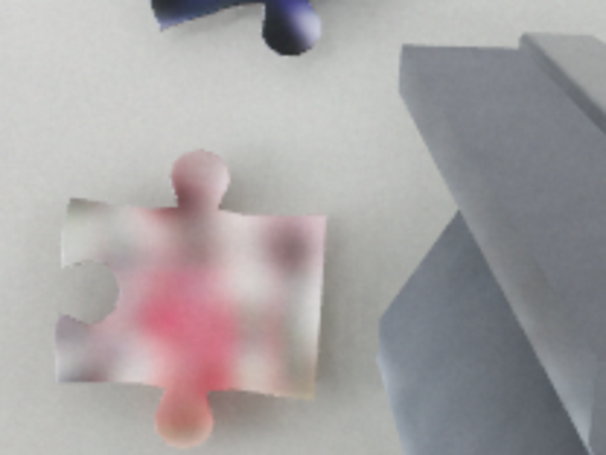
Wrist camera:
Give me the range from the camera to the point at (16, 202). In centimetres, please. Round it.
14

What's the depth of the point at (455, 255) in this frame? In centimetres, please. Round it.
11

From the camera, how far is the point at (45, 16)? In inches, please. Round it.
5

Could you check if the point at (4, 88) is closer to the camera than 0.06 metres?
no

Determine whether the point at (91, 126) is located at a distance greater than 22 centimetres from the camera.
no

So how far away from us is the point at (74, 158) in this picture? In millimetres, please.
138

